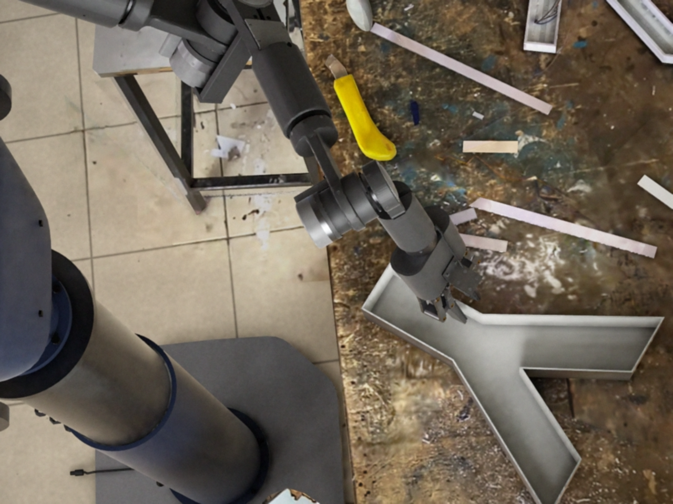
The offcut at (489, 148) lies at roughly 1.91 m from the camera.
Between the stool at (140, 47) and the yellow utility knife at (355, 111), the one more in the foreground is the yellow utility knife.
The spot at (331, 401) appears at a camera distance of 2.79 m.
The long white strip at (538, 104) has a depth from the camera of 1.92 m.
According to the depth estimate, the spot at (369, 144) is 1.91 m from the camera.
